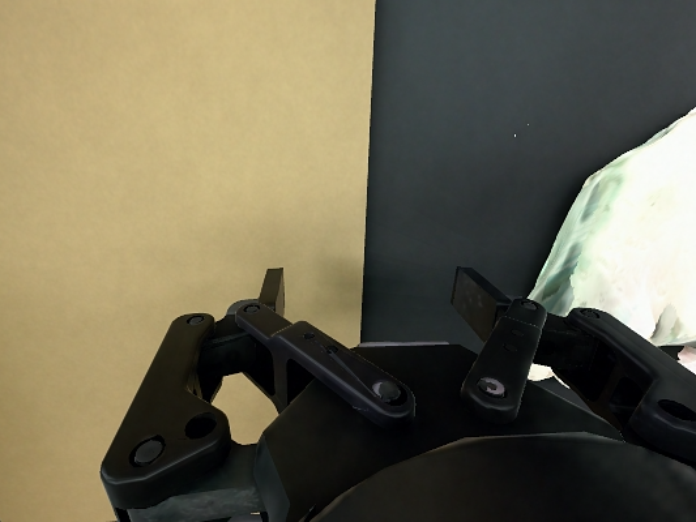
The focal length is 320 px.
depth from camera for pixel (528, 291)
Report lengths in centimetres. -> Pixel (528, 291) appears at a camera distance of 22.8 centimetres.
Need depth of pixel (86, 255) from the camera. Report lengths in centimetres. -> Looking through the camera, pixel (86, 255) is about 18.1 centimetres away.
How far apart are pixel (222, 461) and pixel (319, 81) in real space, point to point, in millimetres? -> The straight-line distance between pixel (222, 461) and pixel (319, 81) is 166 millimetres.
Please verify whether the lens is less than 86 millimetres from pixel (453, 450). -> Yes.
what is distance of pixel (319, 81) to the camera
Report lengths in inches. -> The z-distance from the camera to pixel (319, 81) is 6.4 inches.
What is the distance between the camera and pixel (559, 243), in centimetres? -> The distance from the camera to pixel (559, 243) is 20.9 centimetres.
